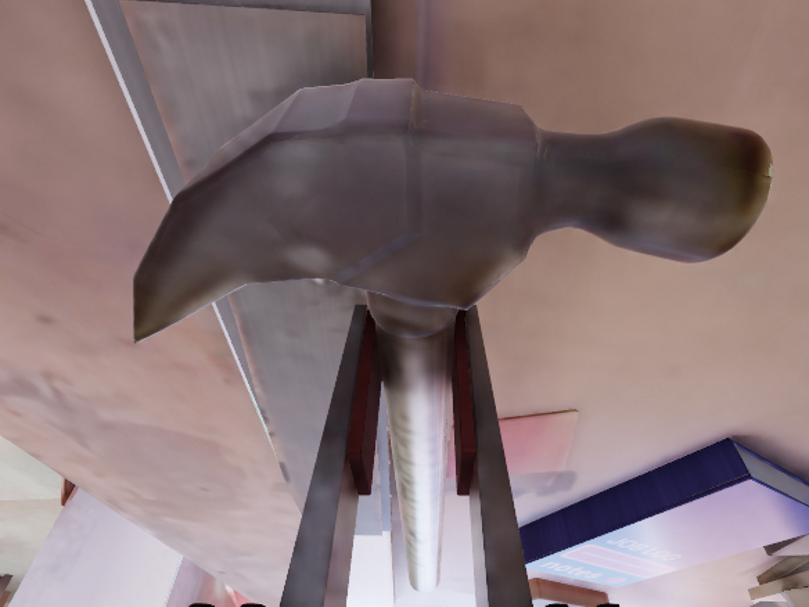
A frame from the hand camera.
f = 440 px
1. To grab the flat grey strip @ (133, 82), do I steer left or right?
For the flat grey strip @ (133, 82), it's left.
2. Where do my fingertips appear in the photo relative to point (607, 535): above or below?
In the photo, the fingertips are above point (607, 535).
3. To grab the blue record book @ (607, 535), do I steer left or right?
For the blue record book @ (607, 535), it's right.
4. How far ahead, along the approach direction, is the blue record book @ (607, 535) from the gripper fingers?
3.1 centimeters more.
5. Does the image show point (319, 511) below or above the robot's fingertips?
Point (319, 511) appears below the robot's fingertips in the image.
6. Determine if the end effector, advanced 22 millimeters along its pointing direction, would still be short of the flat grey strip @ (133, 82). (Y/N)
Y
